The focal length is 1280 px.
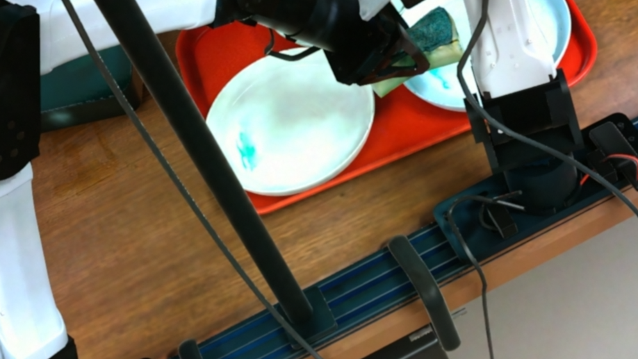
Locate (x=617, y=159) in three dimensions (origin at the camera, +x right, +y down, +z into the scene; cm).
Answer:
(26.8, -1.7, 115.0)

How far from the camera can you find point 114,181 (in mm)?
1368

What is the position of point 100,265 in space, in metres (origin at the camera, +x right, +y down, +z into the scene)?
(-0.225, 0.088, 1.309)

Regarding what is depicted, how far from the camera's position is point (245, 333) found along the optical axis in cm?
119.4

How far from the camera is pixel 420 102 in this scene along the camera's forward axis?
1.304 meters

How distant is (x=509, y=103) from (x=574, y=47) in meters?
0.246

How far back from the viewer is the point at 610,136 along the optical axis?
1166 mm

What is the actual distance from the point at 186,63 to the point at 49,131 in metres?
0.174

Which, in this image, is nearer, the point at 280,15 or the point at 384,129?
the point at 280,15

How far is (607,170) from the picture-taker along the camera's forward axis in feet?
3.750

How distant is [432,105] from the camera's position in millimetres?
1297

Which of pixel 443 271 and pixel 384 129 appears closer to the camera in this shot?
pixel 443 271

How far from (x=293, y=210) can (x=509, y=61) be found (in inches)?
12.67

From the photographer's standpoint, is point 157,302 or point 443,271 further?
point 157,302

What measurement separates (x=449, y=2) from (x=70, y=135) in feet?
1.458

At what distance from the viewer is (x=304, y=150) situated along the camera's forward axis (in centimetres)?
130.7

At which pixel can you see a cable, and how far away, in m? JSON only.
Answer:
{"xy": [93, 55], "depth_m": 0.815}

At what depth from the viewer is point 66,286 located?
130.7 cm
